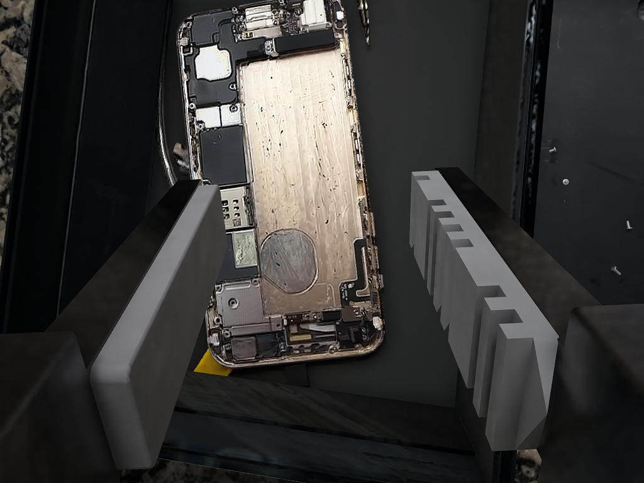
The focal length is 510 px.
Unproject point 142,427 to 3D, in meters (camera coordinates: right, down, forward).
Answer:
(-0.015, 0.015, 0.042)

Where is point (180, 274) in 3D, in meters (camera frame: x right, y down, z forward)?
(-0.015, 0.004, 0.055)

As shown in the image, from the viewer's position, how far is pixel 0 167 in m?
0.22

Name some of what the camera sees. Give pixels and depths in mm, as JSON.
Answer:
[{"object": "cable", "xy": [161, 132], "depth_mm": 205}]

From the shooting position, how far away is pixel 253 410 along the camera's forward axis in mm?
155

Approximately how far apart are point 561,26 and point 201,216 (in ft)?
0.58

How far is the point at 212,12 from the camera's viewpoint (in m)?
0.20

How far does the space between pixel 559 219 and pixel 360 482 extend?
0.12 meters

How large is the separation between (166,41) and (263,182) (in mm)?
72

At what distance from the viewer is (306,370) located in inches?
7.56

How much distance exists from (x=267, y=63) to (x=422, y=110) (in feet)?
0.21

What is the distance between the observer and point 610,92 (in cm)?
18.6

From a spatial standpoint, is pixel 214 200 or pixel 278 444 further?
pixel 278 444

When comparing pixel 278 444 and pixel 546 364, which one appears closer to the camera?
pixel 546 364

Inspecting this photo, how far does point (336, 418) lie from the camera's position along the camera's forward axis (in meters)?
0.16

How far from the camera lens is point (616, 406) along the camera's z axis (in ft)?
0.10

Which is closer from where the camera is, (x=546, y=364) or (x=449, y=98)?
(x=546, y=364)

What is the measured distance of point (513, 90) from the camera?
13.3 cm
